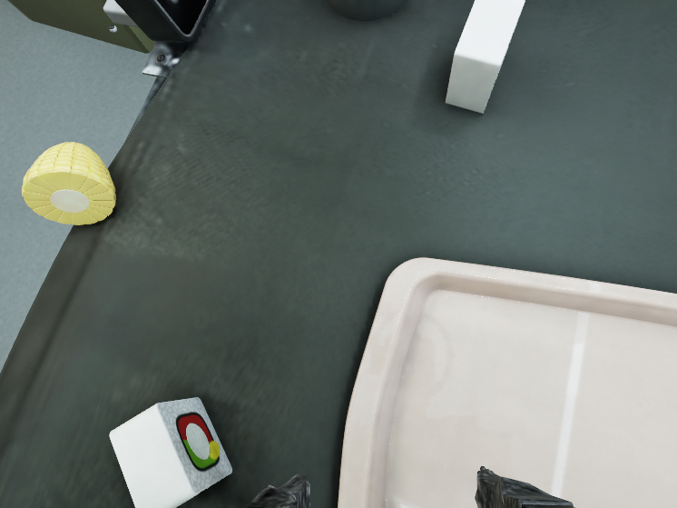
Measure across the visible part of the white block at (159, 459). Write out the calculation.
Real size ≈ 4.0 cm
Edges: (124, 476), (216, 434)
Size in the image = sqrt((216 - 124)^2 + (476 - 434)^2) = 101 px
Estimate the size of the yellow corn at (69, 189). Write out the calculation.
Real size ≈ 4.0 cm
Edges: (43, 216), (101, 159)
Size in the image = sqrt((101 - 43)^2 + (216 - 159)^2) = 81 px
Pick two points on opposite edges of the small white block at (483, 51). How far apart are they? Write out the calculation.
Real size ≈ 2.2 cm
Edges: (458, 42), (504, 59)
Size in the image = sqrt((504 - 458)^2 + (59 - 42)^2) = 49 px
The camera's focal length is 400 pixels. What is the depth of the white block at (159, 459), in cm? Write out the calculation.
Depth = focal length * real size / size in the image = 400 * 4.0 / 101 = 15.8 cm
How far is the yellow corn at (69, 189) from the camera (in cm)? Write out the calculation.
Depth = focal length * real size / size in the image = 400 * 4.0 / 81 = 19.8 cm
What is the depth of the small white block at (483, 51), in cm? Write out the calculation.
Depth = focal length * real size / size in the image = 400 * 2.2 / 49 = 18.0 cm
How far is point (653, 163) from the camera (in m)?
0.198
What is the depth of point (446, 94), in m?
0.219
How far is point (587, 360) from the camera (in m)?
0.176
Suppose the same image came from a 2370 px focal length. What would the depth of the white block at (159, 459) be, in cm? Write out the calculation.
Depth = focal length * real size / size in the image = 2370 * 4.0 / 101 = 93.9 cm
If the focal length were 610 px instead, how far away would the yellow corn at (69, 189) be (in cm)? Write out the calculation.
Depth = focal length * real size / size in the image = 610 * 4.0 / 81 = 30.1 cm
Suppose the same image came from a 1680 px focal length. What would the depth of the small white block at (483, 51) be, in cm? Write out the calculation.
Depth = focal length * real size / size in the image = 1680 * 2.2 / 49 = 75.4 cm
